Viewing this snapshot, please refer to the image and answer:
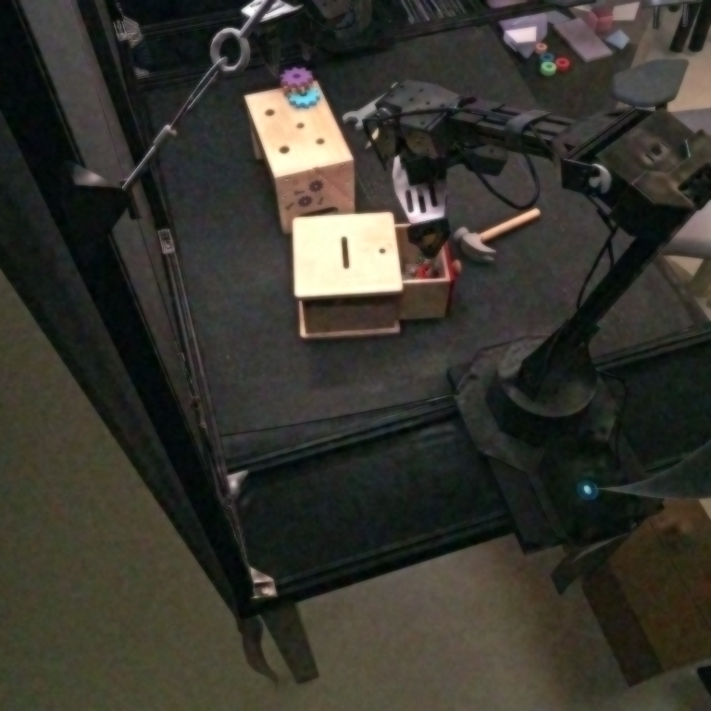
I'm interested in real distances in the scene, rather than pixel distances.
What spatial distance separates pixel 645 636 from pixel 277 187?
1079 millimetres

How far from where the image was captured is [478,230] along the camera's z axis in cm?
116.6

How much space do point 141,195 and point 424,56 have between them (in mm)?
715

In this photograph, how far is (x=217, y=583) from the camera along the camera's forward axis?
2.259 feet

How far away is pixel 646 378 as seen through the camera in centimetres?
100.7

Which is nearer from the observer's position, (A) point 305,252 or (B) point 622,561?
(A) point 305,252

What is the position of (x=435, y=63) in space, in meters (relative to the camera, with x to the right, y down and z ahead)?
(0.161, -0.589, 1.414)

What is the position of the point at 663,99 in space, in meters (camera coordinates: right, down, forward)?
(0.708, -0.589, 1.614)

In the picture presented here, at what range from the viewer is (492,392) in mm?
914

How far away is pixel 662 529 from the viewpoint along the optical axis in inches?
57.35

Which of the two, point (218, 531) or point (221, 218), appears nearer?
point (218, 531)

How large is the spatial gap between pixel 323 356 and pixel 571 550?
0.75 meters

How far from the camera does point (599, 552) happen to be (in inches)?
51.77

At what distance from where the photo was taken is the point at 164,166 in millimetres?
1259

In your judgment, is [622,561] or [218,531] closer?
[218,531]

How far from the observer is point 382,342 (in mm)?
1046

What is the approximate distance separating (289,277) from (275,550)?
0.44 meters
